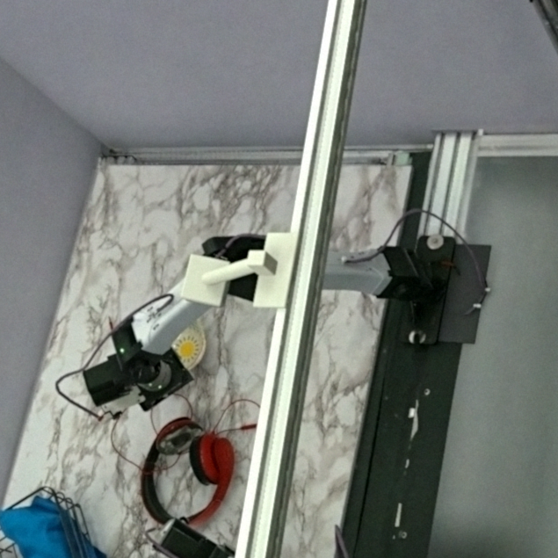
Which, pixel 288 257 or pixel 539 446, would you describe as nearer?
pixel 288 257

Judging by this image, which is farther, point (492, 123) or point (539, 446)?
point (492, 123)

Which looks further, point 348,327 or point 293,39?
point 348,327

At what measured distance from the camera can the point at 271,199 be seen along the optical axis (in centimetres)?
248.5

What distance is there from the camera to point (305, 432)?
7.446 feet

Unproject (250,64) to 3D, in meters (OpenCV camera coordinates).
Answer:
(-0.051, -0.377, 2.274)

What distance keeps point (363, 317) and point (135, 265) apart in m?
0.519

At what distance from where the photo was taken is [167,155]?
8.843 feet

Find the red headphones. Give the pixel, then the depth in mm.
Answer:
(181, 431), 2301 mm

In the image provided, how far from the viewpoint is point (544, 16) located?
190.8cm

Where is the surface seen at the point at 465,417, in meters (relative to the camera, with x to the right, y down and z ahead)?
(0.308, 0.230, 2.146)

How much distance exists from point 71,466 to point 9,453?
14.2cm

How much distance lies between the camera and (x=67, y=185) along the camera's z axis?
8.667 ft

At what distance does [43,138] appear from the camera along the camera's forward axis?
8.430 ft

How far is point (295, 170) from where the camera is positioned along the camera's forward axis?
8.154 feet

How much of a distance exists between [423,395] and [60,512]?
0.665 m

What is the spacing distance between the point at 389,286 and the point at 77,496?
2.444 ft

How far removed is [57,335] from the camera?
2593 millimetres
